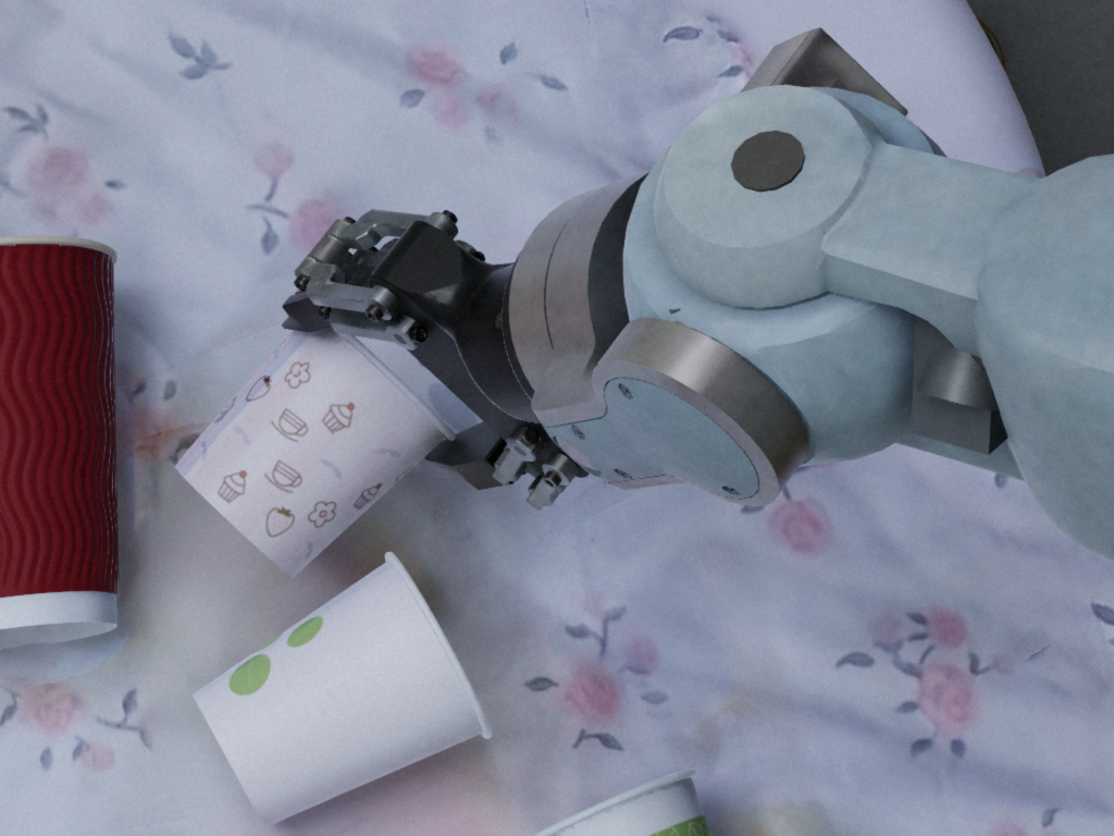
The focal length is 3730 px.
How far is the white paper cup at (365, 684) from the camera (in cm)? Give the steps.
Physical size ≈ 8.2 cm
Endpoints: (227, 760), (447, 640)
Apparent size = √((447 - 227)² + (760 - 640)²) = 251 px
Distance from the camera = focal length × physical size / apparent size = 3730 × 8.2 / 251 = 121.9 cm
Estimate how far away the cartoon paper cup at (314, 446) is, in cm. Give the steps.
Physical size ≈ 7.2 cm
Endpoints: (236, 528), (389, 368)
Apparent size = √((389 - 236)² + (528 - 368)²) = 221 px
Distance from the camera = focal length × physical size / apparent size = 3730 × 7.2 / 221 = 121.5 cm
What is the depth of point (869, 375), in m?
0.939
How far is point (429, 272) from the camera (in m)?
1.124
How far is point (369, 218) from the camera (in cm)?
116.5
